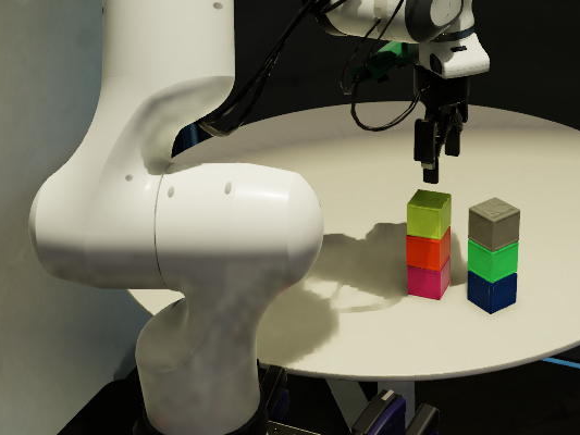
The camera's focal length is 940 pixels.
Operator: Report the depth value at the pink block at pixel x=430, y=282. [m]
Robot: 1.43
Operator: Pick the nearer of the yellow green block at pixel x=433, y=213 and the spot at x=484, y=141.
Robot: yellow green block at pixel x=433, y=213
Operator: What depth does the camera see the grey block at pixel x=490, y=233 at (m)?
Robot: 1.34
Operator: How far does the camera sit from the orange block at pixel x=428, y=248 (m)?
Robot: 1.41
